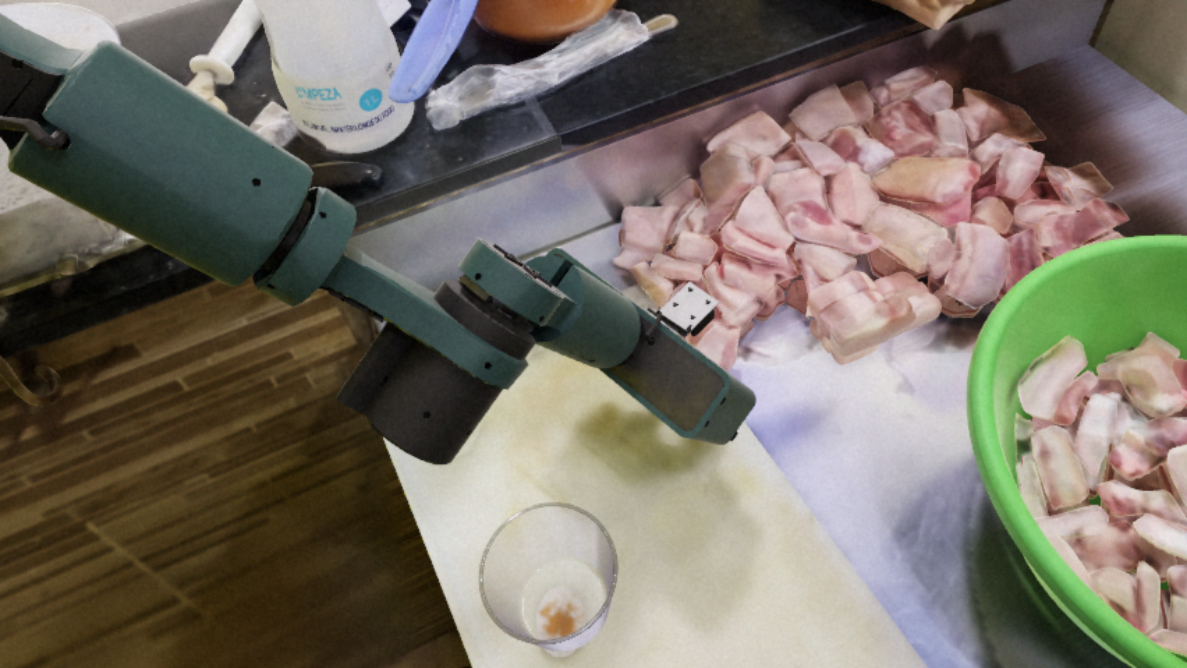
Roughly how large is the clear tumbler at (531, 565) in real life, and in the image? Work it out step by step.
Actual size ~ 8.7 cm
Opposite edges: (487, 545), (610, 602)
Size in pixels = sqrt((610 - 487)**2 + (602 - 545)**2) = 136 px
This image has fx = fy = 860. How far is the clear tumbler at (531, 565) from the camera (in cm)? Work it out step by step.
Distance = focal length * actual size / size in pixels = 860 * 8.7 / 136 = 55.0 cm
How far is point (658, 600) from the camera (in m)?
0.594
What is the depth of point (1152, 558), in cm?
56.8
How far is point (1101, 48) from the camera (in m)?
0.979
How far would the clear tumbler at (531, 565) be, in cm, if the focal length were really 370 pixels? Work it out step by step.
Distance = focal length * actual size / size in pixels = 370 * 8.7 / 136 = 23.7 cm
